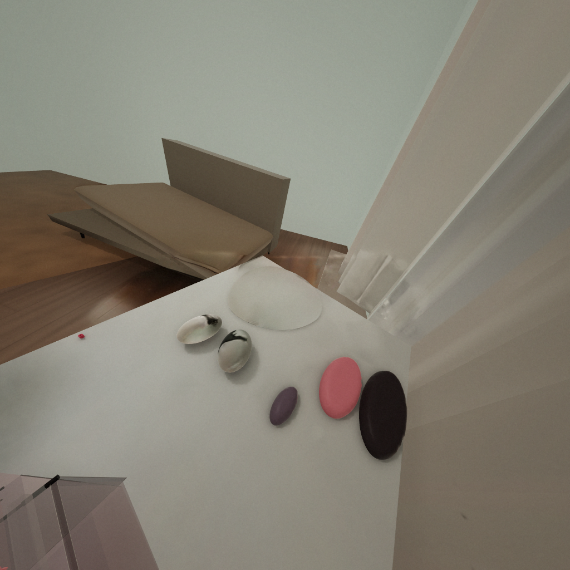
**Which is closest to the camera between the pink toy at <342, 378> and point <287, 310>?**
The pink toy at <342, 378>.

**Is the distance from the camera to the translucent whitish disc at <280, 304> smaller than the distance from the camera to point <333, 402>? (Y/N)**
N.

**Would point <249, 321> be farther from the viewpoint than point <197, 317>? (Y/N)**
Y.

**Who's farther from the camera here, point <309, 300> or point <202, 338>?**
Point <309, 300>.

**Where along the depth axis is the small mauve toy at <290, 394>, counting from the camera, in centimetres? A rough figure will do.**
24 centimetres.

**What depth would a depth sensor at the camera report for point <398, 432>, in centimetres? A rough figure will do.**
24 centimetres.

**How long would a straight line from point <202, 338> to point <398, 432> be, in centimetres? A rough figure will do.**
32 centimetres.

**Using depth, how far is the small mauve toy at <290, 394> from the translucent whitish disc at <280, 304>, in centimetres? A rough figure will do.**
20 centimetres.

